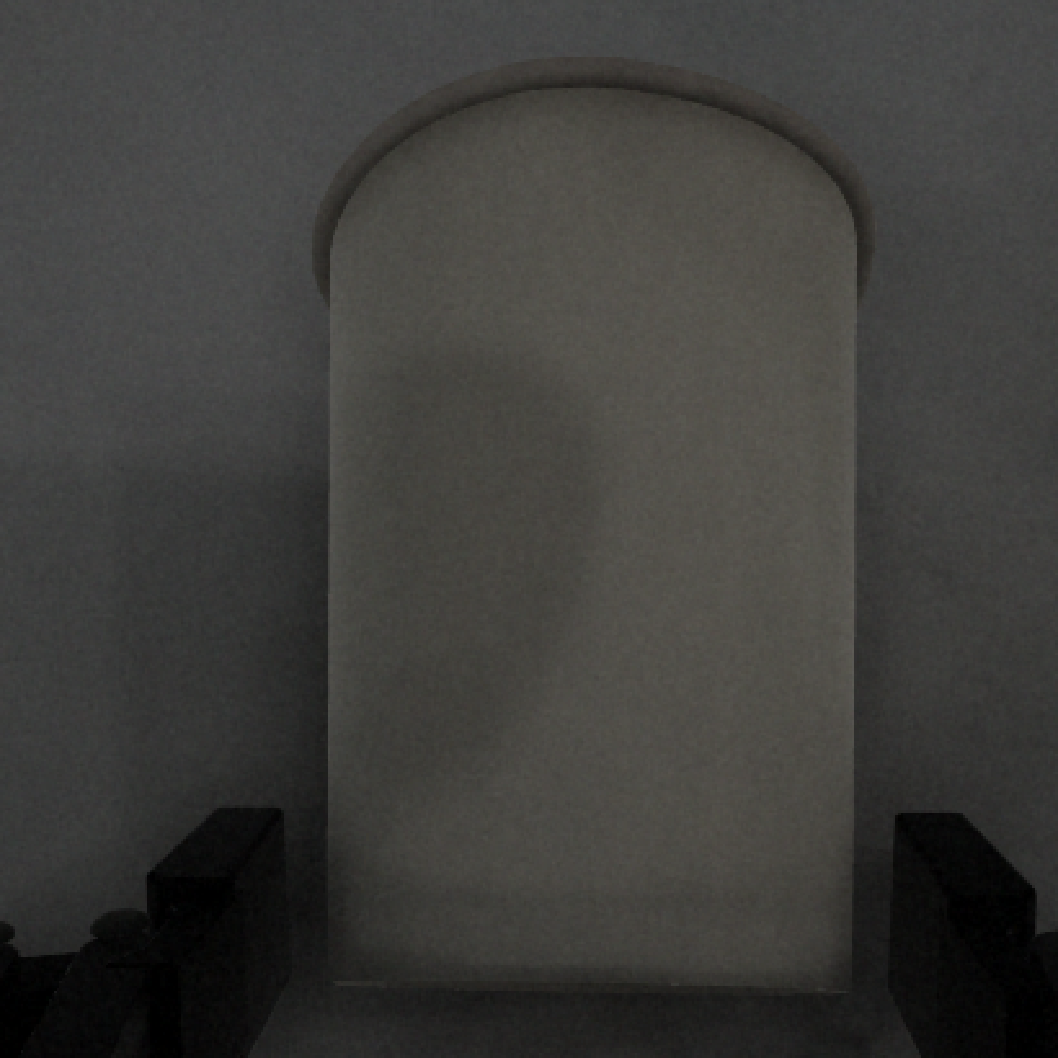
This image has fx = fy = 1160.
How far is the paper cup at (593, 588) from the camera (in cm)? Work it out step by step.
True span ≈ 8.5 cm
Edge pixels: (593, 57), (593, 992)
Apparent span = 992 - 57 = 935 px
Distance = focal length · true span / apparent span = 1160 · 8.5 / 935 = 10.5 cm
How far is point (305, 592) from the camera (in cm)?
15.8
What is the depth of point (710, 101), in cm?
11.4
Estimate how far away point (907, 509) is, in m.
0.178
